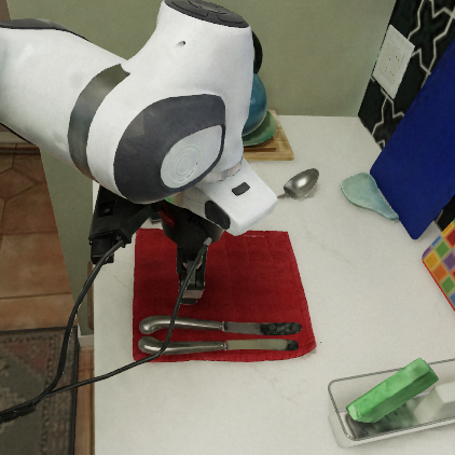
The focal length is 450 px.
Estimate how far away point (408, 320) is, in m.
0.724
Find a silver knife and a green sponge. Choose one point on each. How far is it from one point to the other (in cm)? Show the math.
Silver knife: pixel (240, 343), depth ~ 63.2 cm
Green sponge: pixel (360, 410), depth ~ 49.7 cm
Gap in the image plane ~ 15.0 cm
Depth gap = 63.2 - 49.7 = 13.5 cm
Straight-line distance = sqrt(gap in the image plane**2 + depth gap**2) = sqrt(15.0**2 + 13.5**2) = 20.2 cm
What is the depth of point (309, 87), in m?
1.093
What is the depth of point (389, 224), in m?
0.890
